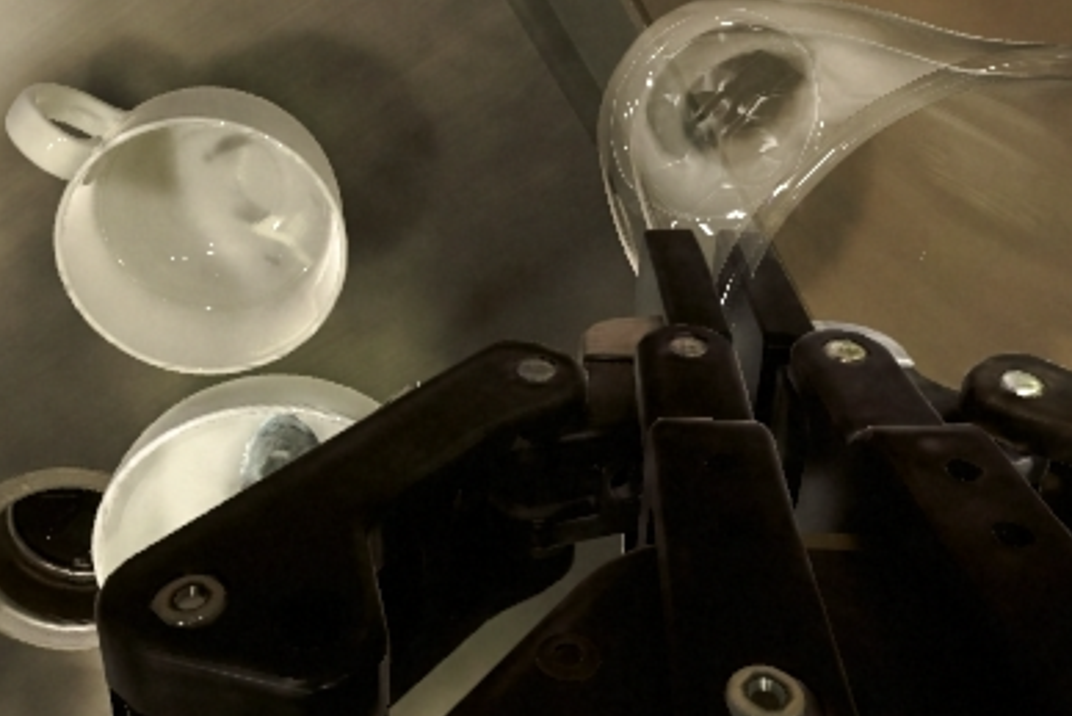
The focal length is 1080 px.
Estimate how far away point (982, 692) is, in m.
0.083
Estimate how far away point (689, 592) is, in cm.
8.2
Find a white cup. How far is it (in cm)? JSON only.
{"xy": [208, 252], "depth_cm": 46.6}
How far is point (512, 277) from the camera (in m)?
0.530
